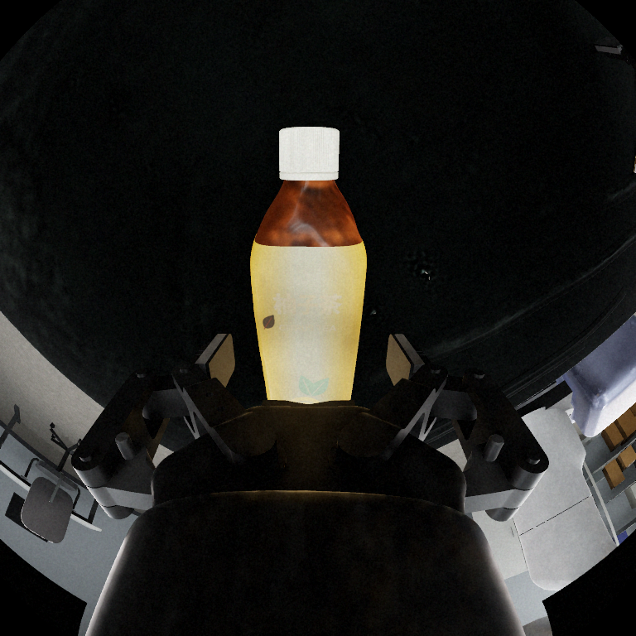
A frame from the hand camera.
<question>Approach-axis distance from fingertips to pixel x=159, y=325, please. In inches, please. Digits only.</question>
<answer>2.3</answer>
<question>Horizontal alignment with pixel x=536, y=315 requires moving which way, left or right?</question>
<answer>right</answer>
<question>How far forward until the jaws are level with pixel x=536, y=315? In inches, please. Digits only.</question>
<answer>2.1</answer>
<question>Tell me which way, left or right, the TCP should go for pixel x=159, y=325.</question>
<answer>left</answer>
